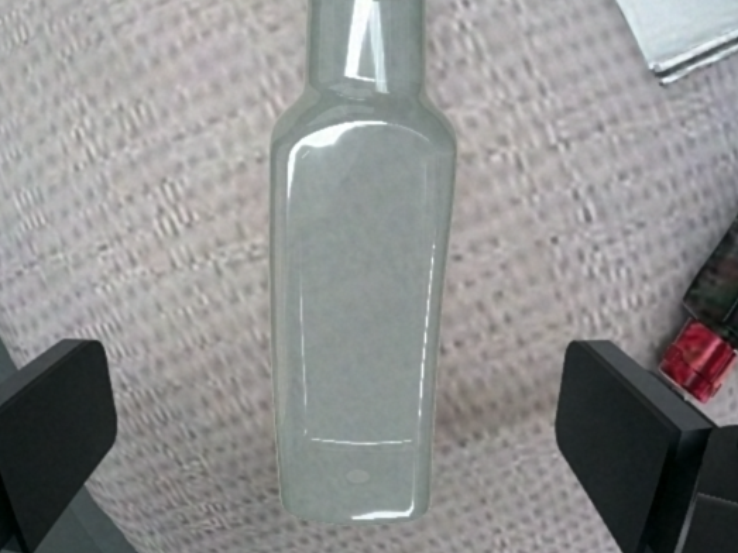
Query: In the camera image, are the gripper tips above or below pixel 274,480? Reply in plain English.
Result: The gripper tips appear above pixel 274,480 in the camera image.
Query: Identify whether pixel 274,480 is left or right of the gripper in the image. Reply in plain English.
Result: Left, that's it.
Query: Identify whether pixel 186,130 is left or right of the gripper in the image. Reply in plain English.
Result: Left, that's it.
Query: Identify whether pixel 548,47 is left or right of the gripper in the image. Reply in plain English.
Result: Right, that's it.
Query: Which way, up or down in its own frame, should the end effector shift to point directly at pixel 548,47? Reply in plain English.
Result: In gripper coordinates, pointing straight at pixel 548,47 requires the gripper to move up.
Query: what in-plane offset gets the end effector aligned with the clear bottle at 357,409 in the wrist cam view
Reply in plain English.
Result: Needs 0.5 cm to the right and 3.6 cm down to point at the clear bottle at 357,409.
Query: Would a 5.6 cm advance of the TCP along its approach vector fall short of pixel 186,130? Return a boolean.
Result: True
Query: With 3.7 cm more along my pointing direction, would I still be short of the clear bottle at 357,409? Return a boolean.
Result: True
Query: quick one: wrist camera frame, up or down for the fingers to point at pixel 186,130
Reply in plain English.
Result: Head up to aim at pixel 186,130.
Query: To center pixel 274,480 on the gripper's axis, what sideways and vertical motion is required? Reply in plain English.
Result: To line the gripper up with pixel 274,480 in its own frame, it should move 3.5 cm to the left and 10.7 cm down.
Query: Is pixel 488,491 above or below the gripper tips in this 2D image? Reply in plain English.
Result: In the 2D image, pixel 488,491 is below the gripper tips.
